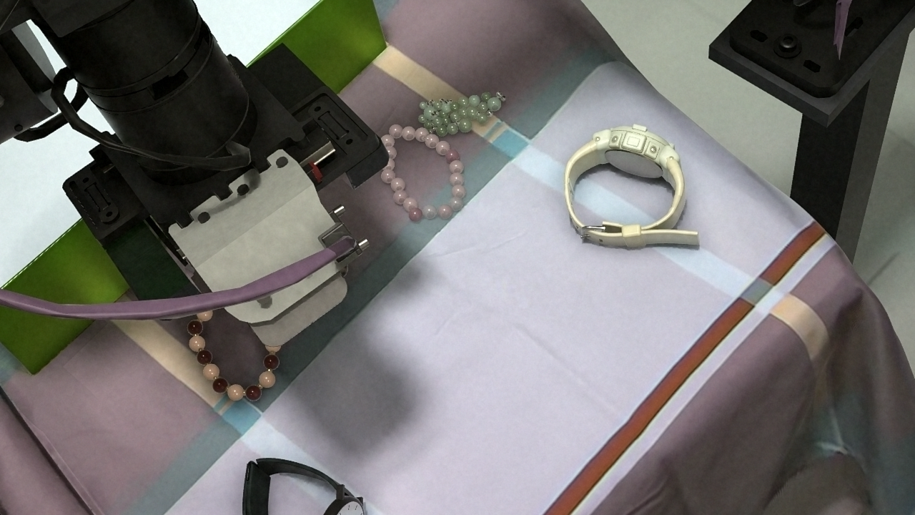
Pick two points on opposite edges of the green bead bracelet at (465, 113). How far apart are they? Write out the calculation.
Physical span ≈ 4.5 cm
Opposite edges: (418, 120), (498, 109)
Apparent span = √((498 - 418)² + (120 - 109)²) = 81 px
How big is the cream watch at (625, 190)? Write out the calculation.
Physical span ≈ 6.5 cm
Opposite edges: (610, 128), (639, 246)
Apparent span = √((639 - 610)² + (246 - 128)²) = 122 px
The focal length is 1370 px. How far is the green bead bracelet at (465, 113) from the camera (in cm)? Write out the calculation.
Depth = focal length · physical span / apparent span = 1370 · 4.5 / 81 = 76.1 cm
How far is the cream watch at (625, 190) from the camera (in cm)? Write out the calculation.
Depth = focal length · physical span / apparent span = 1370 · 6.5 / 122 = 73.0 cm
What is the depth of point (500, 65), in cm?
78.6
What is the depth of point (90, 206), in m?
0.63
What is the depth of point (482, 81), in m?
0.78
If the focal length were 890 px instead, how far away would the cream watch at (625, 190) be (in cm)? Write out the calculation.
Depth = focal length · physical span / apparent span = 890 · 6.5 / 122 = 47.4 cm
